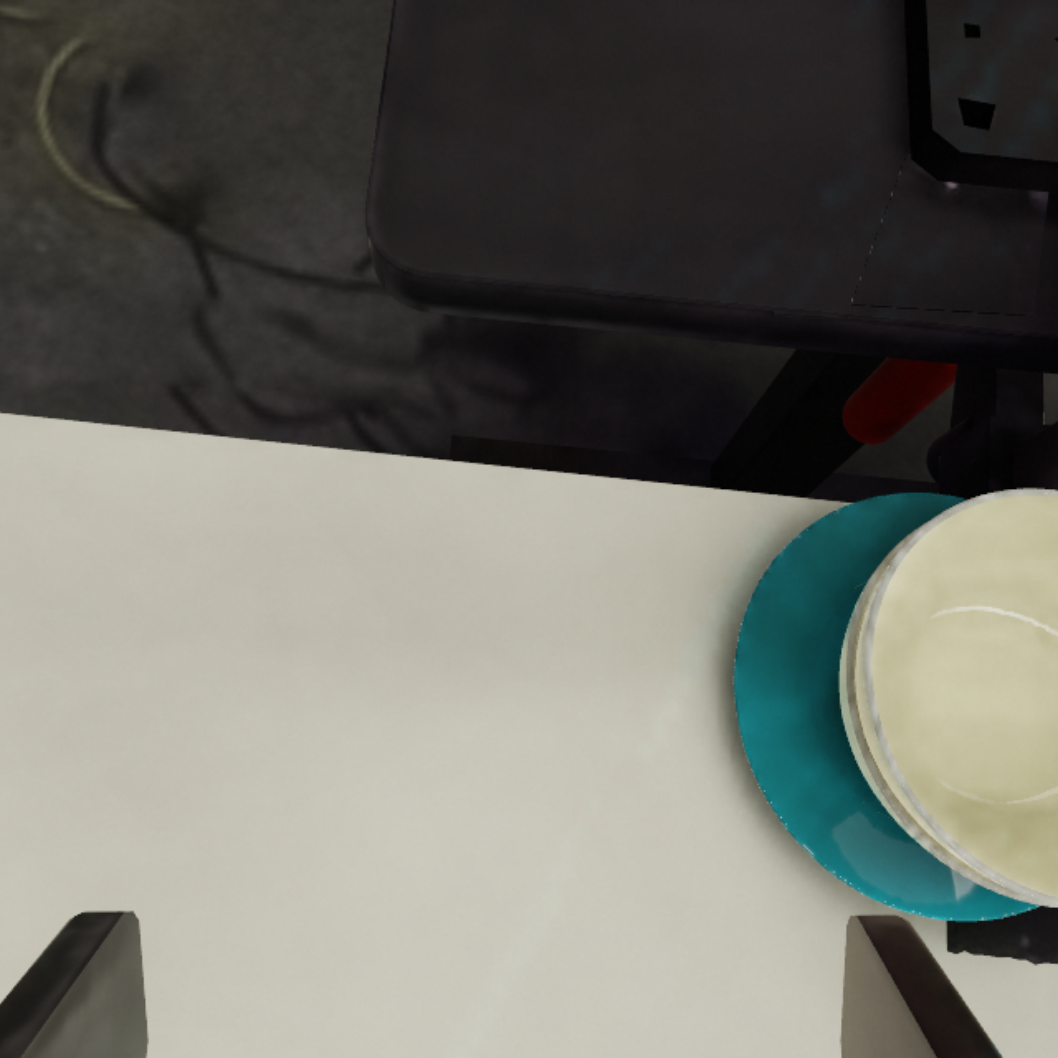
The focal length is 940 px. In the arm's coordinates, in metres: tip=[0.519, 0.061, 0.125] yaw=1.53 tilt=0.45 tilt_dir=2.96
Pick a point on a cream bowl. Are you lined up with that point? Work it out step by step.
Cream bowl: at (1045, 703)
Where the gripper would land: (484, 873)
Error right in the image: about 0.129 m
Error up in the image: about 0.038 m
Image right, in the arm's axes = (cos(yaw), sin(yaw)) = (cos(1.53), sin(1.53)) = (0.041, 0.999)
Image up, in the arm's axes = (-sin(yaw), cos(yaw)) = (-0.999, 0.041)
Move = error right * image right + error up * image up = 0.129 * (0.041, 0.999) + 0.038 * (-0.999, 0.041) = (-0.033, 0.130) m
New position = tip + move = (0.519, 0.061) + (-0.033, 0.130) = (0.486, 0.191) m
Distance to move = sqrt((-0.033)^2 + 0.130^2) = 0.134 m
Lined up (within 0.02 m)? 0.134 >= 0.02, so no
